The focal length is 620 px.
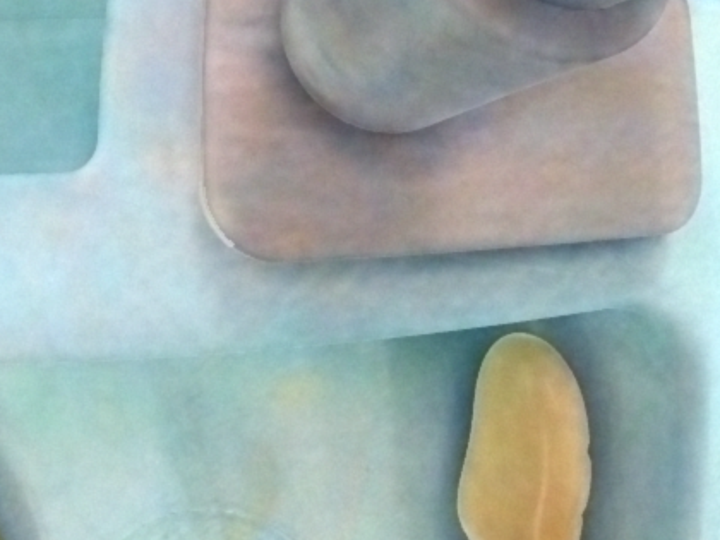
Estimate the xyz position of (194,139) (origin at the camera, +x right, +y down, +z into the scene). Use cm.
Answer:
(-2.3, -1.7, 8.1)

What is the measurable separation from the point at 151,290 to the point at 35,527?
95 millimetres

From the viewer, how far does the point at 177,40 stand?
0.079m

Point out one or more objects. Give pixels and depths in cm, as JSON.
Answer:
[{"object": "elongated lumpy food", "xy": [544, 456], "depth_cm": 13.4}]

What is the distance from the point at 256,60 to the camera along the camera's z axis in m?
0.074

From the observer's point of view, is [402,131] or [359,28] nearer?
[359,28]

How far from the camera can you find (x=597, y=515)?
145mm

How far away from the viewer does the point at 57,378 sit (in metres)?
0.131

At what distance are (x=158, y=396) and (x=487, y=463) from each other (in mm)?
79

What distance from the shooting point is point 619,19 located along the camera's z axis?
42mm

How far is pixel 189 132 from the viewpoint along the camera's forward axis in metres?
0.081

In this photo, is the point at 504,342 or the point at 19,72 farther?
the point at 504,342

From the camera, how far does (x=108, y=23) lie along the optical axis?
0.076 metres

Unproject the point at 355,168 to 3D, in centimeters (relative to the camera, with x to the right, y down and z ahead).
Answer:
(-0.1, -1.3, 7.9)

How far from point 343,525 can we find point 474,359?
5.7cm

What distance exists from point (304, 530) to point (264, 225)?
0.104 m

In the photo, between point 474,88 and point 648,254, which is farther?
point 648,254

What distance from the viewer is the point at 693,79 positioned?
96 mm
